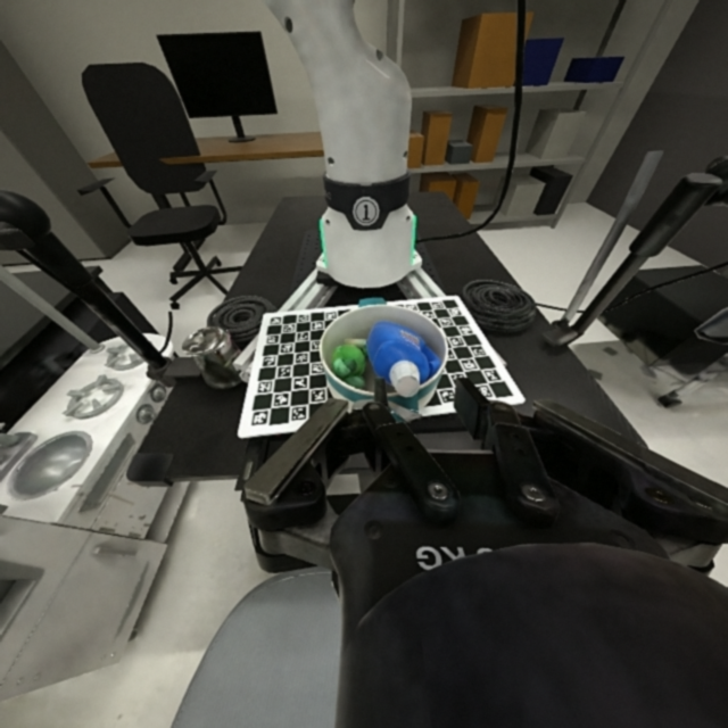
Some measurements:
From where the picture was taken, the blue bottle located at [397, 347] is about 0.218m away.
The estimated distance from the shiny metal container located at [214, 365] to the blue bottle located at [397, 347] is 0.249m.
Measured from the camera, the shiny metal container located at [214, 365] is 0.329m away.
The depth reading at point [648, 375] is 1.307m.
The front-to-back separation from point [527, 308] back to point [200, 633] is 0.314m.
